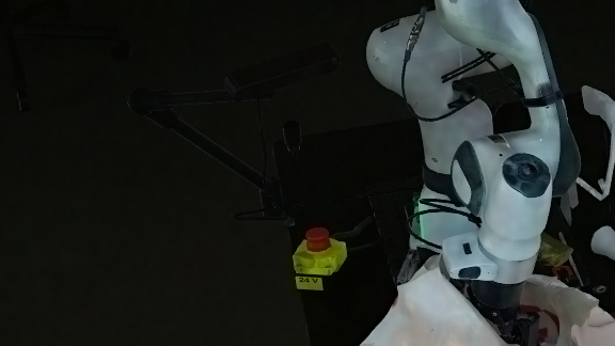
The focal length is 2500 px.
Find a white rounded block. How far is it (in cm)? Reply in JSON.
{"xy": [597, 101], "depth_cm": 387.8}
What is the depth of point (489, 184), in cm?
343.4
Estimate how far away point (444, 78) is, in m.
3.761
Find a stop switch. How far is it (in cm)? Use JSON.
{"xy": [313, 264], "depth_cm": 392.1}
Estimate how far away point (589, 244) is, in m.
3.995
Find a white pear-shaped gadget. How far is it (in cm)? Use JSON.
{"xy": [606, 236], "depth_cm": 392.6}
